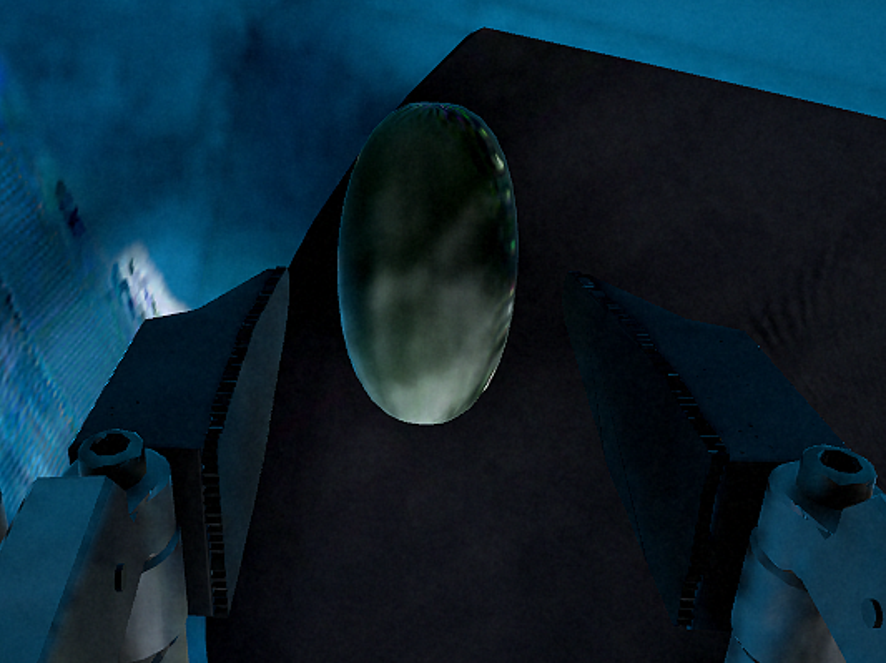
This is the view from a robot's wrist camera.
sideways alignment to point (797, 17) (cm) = 5 to the right
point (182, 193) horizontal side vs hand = left
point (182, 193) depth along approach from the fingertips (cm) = 2
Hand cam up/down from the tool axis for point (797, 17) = up
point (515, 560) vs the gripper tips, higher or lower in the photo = lower
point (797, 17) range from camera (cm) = 12
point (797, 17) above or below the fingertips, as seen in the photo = above
